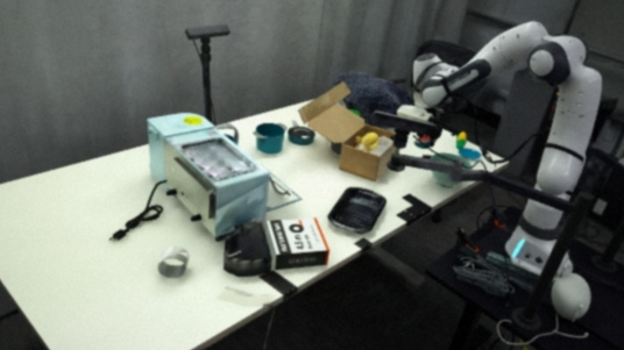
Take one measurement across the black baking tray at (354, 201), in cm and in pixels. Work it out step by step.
True size ≈ 15.6 cm
Opposite edges: (337, 200), (377, 220)
Size in the image = √((377 - 337)² + (220 - 200)²) = 45 px
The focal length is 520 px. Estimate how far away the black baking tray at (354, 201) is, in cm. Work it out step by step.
Depth = focal length · true size / size in the image = 520 · 15.6 / 45 = 180.3 cm
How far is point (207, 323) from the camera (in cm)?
127.8
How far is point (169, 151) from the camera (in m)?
1.583
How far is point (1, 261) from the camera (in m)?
1.345
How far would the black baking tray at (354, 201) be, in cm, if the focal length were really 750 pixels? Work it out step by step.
Depth = focal length · true size / size in the image = 750 · 15.6 / 45 = 260.0 cm
